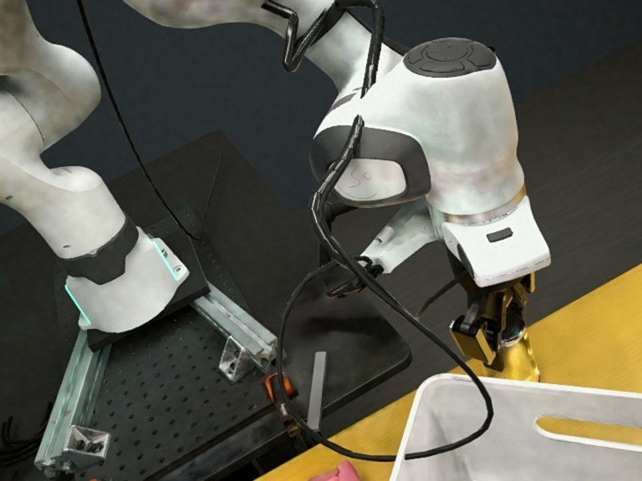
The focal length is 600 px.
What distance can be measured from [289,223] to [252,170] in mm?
263

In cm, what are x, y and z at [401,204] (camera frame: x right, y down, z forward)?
(31.3, -14.1, 234.4)

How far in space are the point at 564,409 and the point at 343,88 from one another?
0.349 metres

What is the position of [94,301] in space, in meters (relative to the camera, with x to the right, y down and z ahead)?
(-0.335, 0.090, 0.897)

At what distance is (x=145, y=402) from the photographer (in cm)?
85.7

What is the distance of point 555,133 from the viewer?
239.5cm

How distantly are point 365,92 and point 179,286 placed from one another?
1.822ft

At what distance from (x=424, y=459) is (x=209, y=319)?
0.479 m

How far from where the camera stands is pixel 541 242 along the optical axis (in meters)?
0.497

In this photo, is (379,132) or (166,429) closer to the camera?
(379,132)

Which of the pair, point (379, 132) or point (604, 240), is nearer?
point (379, 132)

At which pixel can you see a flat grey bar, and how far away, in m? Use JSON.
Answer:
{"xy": [320, 364], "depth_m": 0.814}

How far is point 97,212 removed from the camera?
83.3 cm

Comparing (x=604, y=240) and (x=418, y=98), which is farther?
(x=604, y=240)

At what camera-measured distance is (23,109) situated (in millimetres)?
736

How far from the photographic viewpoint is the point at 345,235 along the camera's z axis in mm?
2300

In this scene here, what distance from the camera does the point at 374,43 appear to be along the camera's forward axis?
1.762 feet

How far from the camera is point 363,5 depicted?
0.568 meters
